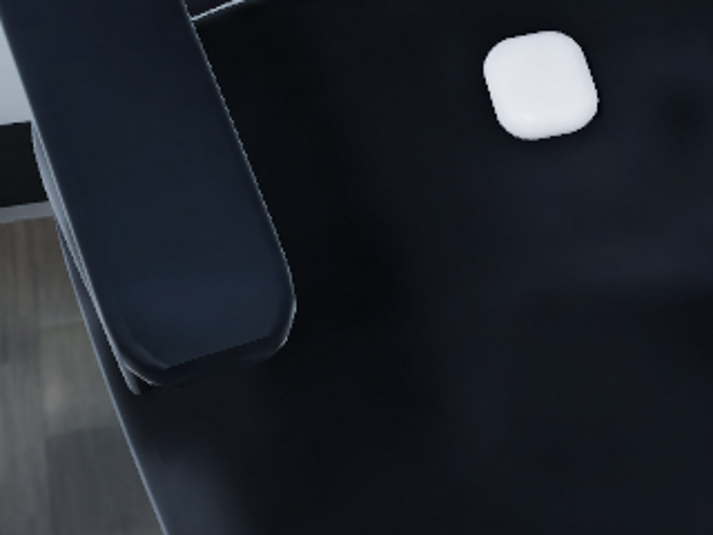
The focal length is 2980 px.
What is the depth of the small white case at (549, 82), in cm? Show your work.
True span ≈ 5.1 cm
Edge pixels: (492, 99), (589, 71)
Apparent span = √((589 − 492)² + (99 − 71)²) = 101 px
Depth = focal length × true span ÷ apparent span = 2980 × 5.1 ÷ 101 = 150.5 cm
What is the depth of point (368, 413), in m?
1.392
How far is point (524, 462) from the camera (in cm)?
137.8
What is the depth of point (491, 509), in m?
1.360
